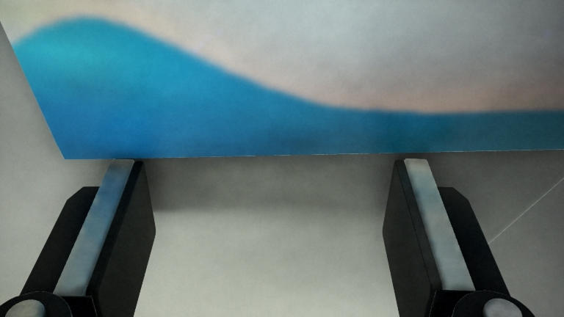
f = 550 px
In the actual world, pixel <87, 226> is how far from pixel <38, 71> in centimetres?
roughly 2.8 centimeters
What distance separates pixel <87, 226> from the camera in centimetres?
roughly 9.7 centimeters
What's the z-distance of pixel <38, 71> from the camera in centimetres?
roughly 9.2 centimeters
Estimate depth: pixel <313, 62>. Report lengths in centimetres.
roughly 8.5 centimeters
